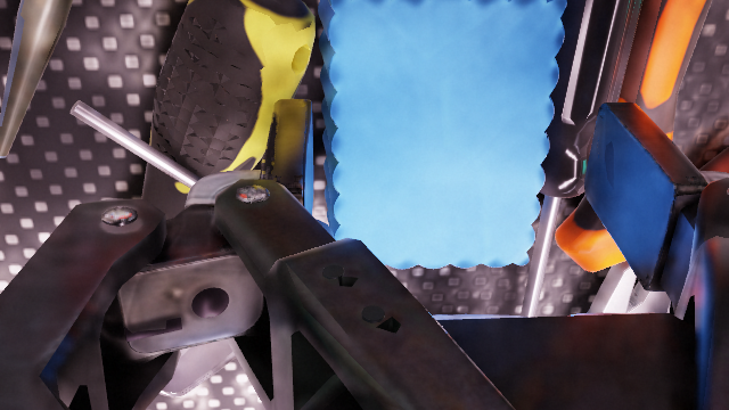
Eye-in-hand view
[request] Tell me the distance from the viewpoint to the steel rod at pixel (145, 152). (Unit: centimeters) Answer in JSON.
[reply] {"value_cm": 15.0}
[request] Between pixel (676, 386) and pixel (551, 131), which is nearer the lens? Answer in JSON.
[reply] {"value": "pixel (676, 386)"}
[request] in the picture how much farther away pixel (381, 252) is than pixel (395, 7)
(Unit: centimeters) Answer in JSON.
[reply] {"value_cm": 2.7}
[request] How far does the camera sit from pixel (194, 350)? (Unit: centimeters) Answer in JSON.
[reply] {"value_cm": 19.6}
[request] Estimate the camera's range to pixel (340, 215). (Unit: centimeters) Answer in JSON.
[reply] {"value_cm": 16.6}
[request] At what distance from the camera does pixel (551, 187) appear? (Unit: centimeters) Answer in JSON.
[reply] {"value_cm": 17.8}
[request] Can you measure pixel (395, 7) to the steel rod at pixel (145, 152)? (Unit: centimeters) Answer in JSON.
[reply] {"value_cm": 5.6}
